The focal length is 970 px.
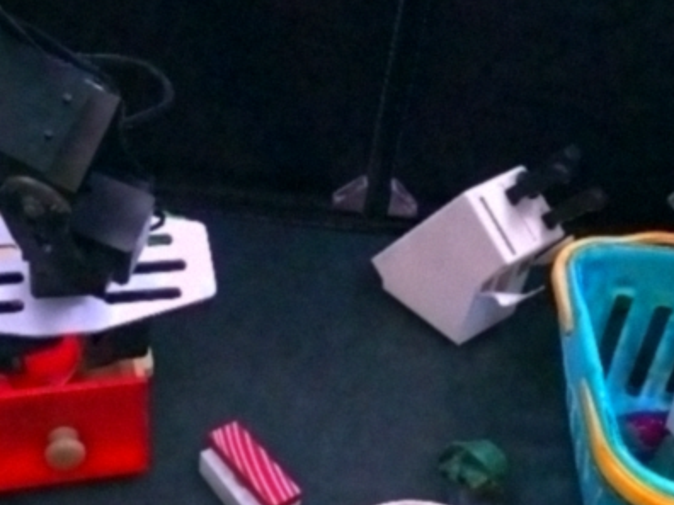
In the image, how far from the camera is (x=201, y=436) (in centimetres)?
69.5

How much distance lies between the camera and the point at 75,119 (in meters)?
0.35

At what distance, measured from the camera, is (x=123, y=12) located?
32.20 inches

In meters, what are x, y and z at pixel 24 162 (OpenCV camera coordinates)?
(-0.108, -0.031, 0.334)

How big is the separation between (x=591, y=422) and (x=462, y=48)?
37.4cm

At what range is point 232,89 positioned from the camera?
860mm

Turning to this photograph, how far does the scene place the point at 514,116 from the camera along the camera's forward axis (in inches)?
34.65

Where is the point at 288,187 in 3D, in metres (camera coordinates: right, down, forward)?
(-0.047, -0.059, 0.927)

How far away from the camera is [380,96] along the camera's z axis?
2.843 feet

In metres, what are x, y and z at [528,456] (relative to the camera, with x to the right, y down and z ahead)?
(0.142, 0.154, 0.726)

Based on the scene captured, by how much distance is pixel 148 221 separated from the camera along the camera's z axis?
40.8cm

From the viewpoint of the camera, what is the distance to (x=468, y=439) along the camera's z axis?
73.1cm

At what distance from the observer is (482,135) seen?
89.1 centimetres

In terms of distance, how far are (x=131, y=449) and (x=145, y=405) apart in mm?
43
